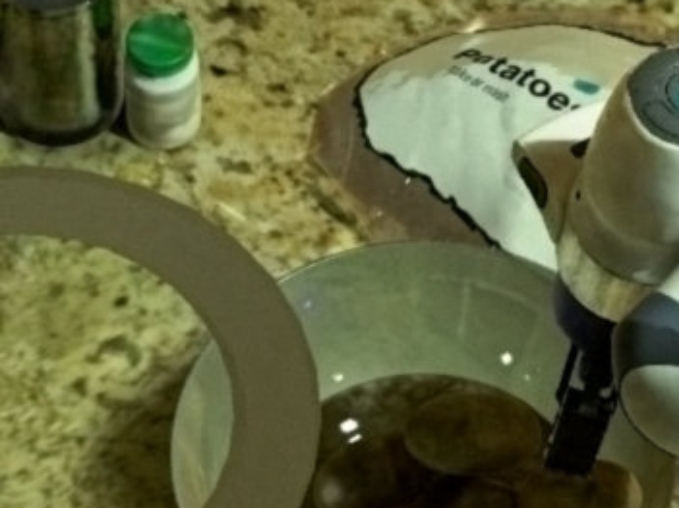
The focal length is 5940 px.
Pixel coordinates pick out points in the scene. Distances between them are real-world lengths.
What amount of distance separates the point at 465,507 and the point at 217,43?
0.414 m

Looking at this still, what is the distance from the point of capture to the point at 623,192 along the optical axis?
3.130 m

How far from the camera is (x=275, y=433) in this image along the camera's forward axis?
1756 millimetres

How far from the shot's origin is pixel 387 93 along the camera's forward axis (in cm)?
364.5

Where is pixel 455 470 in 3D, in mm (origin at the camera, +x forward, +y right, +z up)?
(3483, 68, -127)

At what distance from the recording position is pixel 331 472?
3.497 metres

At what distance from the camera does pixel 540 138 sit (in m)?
3.253

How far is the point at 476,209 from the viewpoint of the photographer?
3.600 meters

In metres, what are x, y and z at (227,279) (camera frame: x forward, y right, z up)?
(1.788, -0.034, -0.008)

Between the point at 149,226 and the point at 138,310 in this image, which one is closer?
the point at 149,226

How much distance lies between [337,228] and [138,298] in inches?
5.21

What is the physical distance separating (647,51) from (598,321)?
1.509 feet

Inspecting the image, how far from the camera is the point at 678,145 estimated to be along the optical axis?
3087 millimetres

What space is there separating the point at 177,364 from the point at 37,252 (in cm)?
12.1

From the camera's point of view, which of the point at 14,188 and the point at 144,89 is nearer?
the point at 14,188

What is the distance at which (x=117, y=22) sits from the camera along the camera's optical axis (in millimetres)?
3638

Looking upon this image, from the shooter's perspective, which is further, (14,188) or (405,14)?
(405,14)
